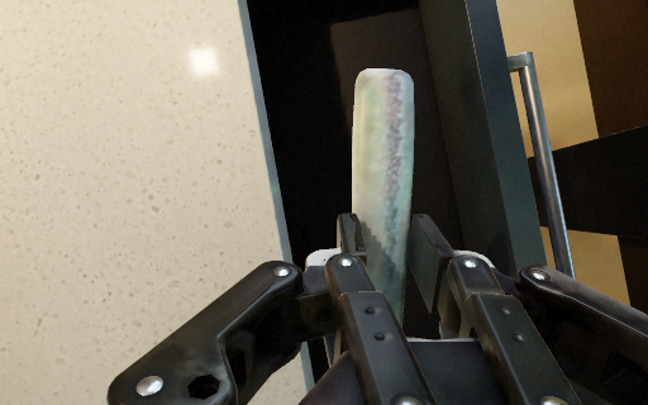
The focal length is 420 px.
pixel (210, 193) distance from viewpoint	0.28 m
measured depth of pixel (94, 90)	0.28 m
pixel (647, 190) z-depth	0.37 m
farther from camera (pixel (377, 162) vs pixel (38, 391))	pixel (38, 391)
pixel (34, 201) camera range	0.28 m
